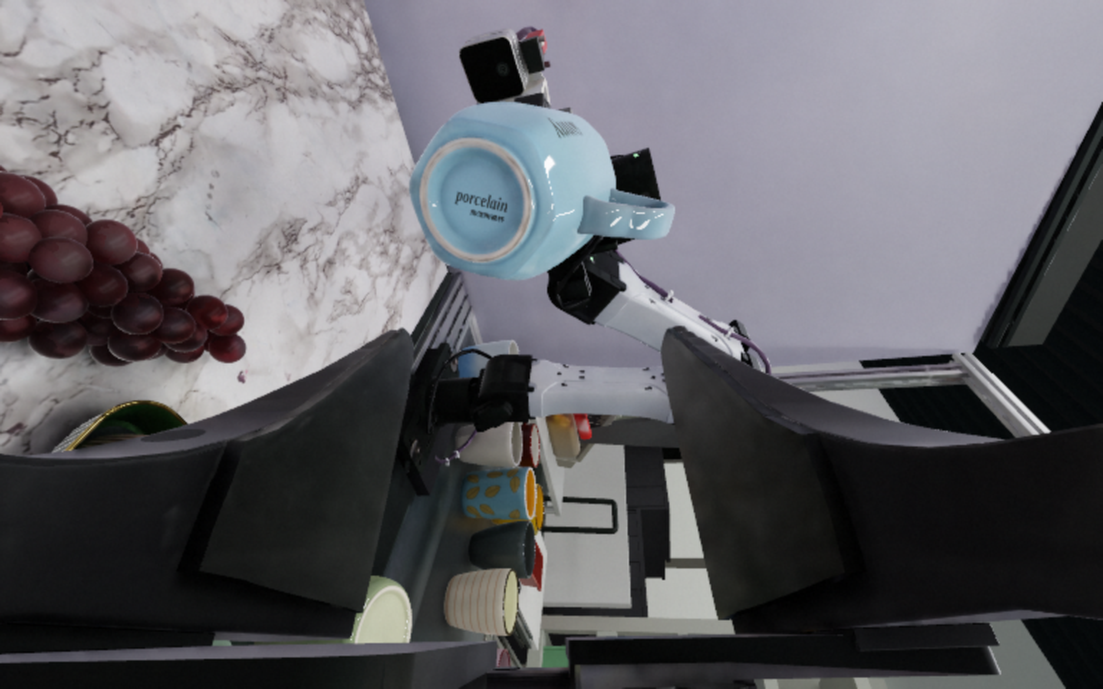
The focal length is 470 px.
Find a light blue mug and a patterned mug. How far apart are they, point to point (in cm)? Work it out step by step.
Light blue mug: pixel (481, 178), depth ~ 18.0 cm
Patterned mug: pixel (484, 487), depth ~ 77.5 cm
Offset across the image ~ 31.3 cm
Depth offset = 77.5 - 18.0 = 59.5 cm
Total distance = sqrt(offset across the image**2 + depth offset**2) = sqrt(31.3**2 + 59.5**2) = 67.2 cm
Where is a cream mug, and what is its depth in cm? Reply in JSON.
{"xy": [484, 592], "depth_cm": 68.2}
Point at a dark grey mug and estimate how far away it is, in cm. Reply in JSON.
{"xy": [500, 544], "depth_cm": 78.1}
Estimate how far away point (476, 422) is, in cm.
61.6
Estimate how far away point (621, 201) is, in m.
0.26
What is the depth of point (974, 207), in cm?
74.5
